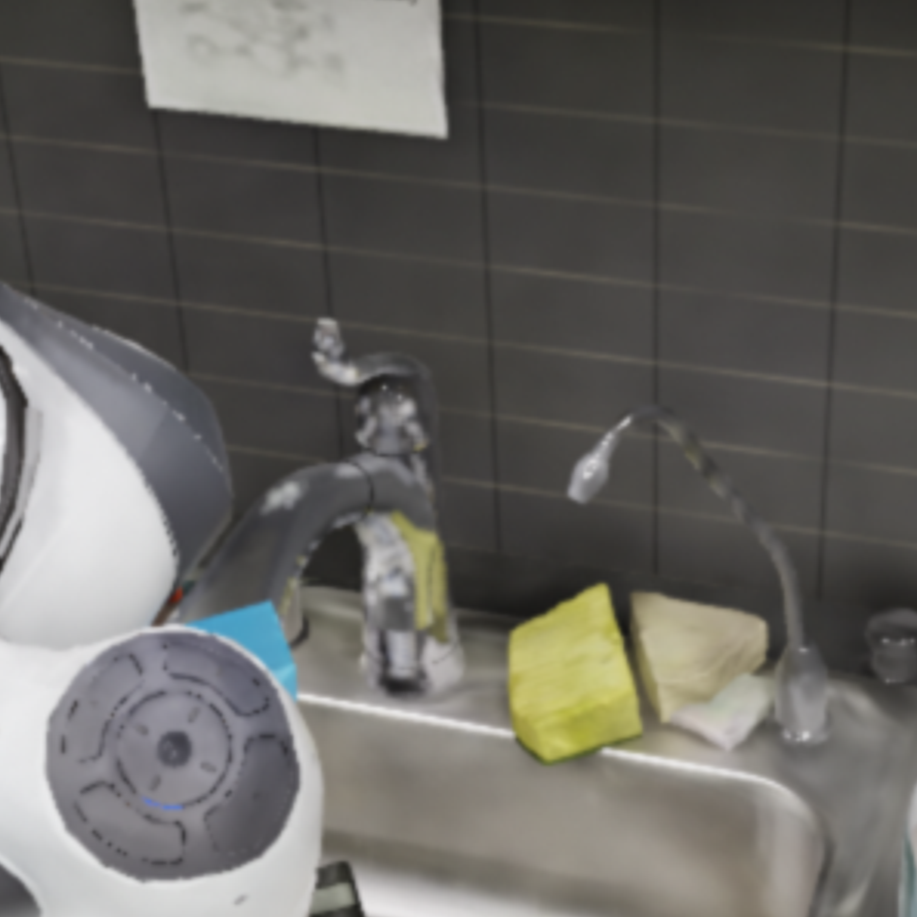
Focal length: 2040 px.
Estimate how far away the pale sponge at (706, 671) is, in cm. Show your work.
Real size ≈ 6.4 cm
Opposite edges: (639, 671), (753, 671)
Size in the image = 753 - 639 = 114 px
Distance from the camera = focal length × real size / size in the image = 2040 × 6.4 / 114 = 114.5 cm
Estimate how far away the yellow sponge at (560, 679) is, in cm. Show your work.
Real size ≈ 6.3 cm
Opposite edges: (510, 694), (626, 660)
Size in the image = √((626 - 510)² + (694 - 660)²) = 121 px
Distance from the camera = focal length × real size / size in the image = 2040 × 6.3 / 121 = 106.2 cm
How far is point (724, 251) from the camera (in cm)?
108.3
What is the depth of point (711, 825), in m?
1.06
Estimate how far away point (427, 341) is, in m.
1.16
